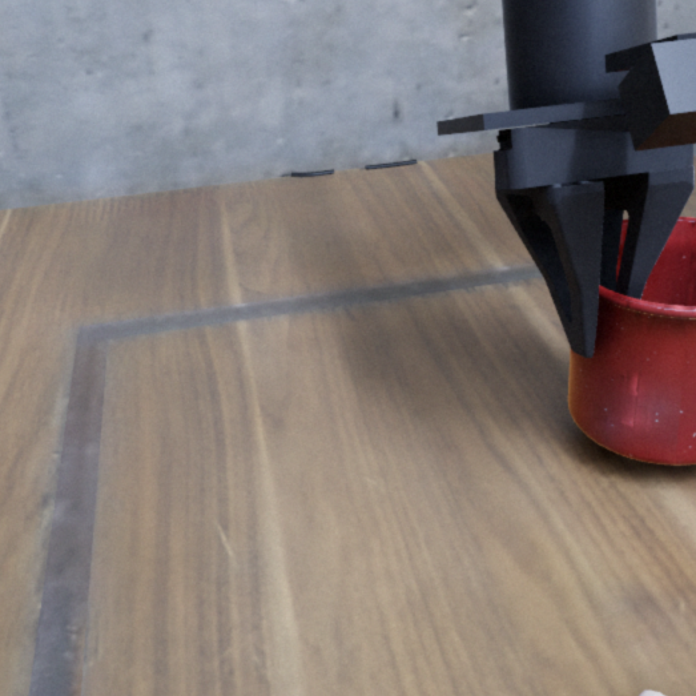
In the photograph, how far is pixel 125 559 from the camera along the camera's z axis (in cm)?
36.4

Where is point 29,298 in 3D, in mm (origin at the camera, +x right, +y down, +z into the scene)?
(-209, -32, 568)

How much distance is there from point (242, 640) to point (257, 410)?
0.15m

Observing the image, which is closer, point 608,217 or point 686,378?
point 686,378

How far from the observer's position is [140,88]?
684mm

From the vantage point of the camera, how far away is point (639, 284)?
0.35 m

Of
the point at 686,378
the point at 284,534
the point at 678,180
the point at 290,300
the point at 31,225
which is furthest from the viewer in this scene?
the point at 31,225

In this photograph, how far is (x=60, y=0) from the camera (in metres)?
0.64

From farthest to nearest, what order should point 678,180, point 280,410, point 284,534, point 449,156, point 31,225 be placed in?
point 449,156, point 31,225, point 280,410, point 284,534, point 678,180

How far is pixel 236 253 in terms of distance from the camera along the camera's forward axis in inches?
24.05

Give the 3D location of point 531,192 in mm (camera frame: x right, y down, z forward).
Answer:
(70, -59, 333)

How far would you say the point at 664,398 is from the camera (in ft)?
1.17

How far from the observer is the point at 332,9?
0.68m

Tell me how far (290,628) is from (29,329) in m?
0.29

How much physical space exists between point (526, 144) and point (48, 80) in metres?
0.48

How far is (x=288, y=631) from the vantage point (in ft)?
1.08

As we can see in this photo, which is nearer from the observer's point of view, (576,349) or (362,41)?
(576,349)

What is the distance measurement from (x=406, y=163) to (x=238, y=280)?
235mm

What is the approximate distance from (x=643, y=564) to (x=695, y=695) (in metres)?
0.06

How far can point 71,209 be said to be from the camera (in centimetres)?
69.6

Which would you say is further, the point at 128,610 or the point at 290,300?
the point at 290,300

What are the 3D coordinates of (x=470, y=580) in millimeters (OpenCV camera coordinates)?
(48, 91, 346)

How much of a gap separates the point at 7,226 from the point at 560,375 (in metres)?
0.45
